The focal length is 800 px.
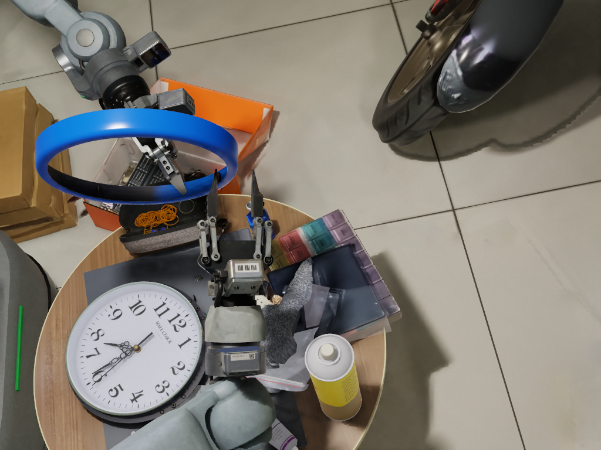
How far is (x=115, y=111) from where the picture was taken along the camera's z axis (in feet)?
2.870

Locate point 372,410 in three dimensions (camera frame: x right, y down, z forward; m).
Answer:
(0.110, 0.285, 1.224)

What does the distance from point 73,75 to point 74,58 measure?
0.025m

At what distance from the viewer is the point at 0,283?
1.431 metres

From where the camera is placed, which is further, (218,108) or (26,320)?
(218,108)

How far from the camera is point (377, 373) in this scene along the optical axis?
49.24 inches

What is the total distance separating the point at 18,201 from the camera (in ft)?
5.223

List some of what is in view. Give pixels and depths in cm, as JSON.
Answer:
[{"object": "colourful pill organizer", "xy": [297, 239], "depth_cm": 134.5}, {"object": "yellow spray can", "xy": [336, 402], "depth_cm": 113.4}]

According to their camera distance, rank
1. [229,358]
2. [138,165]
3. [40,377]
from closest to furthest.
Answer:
[229,358]
[40,377]
[138,165]

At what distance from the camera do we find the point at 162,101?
1.123 m

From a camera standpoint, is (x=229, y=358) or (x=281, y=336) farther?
(x=281, y=336)

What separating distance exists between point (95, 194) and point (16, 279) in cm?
47.6

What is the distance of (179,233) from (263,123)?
0.490 meters

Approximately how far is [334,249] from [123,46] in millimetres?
464

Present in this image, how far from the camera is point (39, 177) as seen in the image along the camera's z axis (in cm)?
165.8

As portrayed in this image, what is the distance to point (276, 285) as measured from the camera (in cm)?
130.3

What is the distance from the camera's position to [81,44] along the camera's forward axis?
1.161m

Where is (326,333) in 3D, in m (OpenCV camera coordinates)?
(0.040, 0.170, 1.253)
